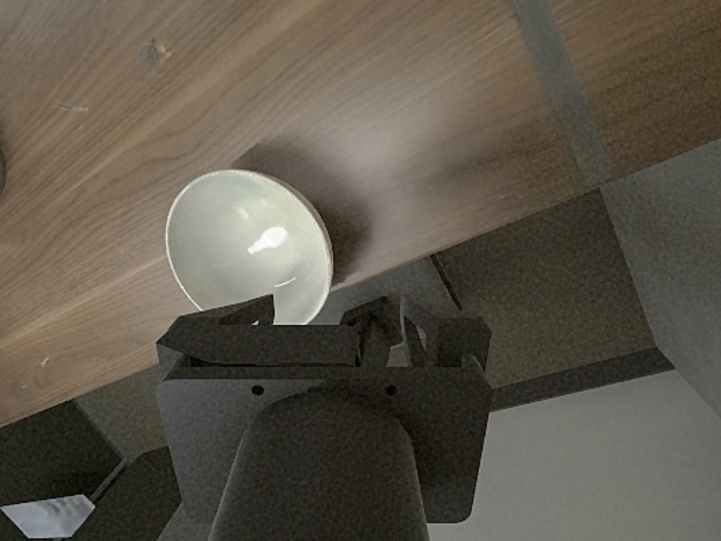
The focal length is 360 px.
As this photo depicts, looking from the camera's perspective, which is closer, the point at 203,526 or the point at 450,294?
the point at 203,526

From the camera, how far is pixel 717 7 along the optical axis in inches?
8.59

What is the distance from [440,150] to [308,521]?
0.263 meters

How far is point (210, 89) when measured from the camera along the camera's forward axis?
299 mm

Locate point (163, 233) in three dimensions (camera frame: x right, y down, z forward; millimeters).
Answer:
(-203, -40, 369)

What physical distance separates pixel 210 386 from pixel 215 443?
23 mm

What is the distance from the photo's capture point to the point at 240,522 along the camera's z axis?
83 millimetres

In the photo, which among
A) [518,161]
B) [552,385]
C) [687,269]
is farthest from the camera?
[552,385]

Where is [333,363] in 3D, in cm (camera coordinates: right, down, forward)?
(-0.8, 2.9, 11.5)

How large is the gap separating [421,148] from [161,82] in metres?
0.233

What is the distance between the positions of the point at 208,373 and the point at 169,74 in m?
0.300

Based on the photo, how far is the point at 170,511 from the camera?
1.461m

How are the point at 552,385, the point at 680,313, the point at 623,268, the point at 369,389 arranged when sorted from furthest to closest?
the point at 552,385 > the point at 623,268 > the point at 680,313 > the point at 369,389

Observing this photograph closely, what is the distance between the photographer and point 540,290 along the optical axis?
121.3 cm

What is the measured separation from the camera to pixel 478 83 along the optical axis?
259mm

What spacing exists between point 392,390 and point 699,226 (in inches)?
30.89

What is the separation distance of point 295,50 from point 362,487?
294 millimetres

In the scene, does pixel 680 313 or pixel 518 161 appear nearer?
pixel 518 161

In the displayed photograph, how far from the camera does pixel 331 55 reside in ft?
0.886

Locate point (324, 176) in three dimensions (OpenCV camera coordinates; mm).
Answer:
(-31, -83, 310)

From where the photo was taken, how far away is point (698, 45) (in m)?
0.227

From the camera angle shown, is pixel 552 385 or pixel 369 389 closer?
pixel 369 389

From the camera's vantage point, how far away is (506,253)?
3.888 ft
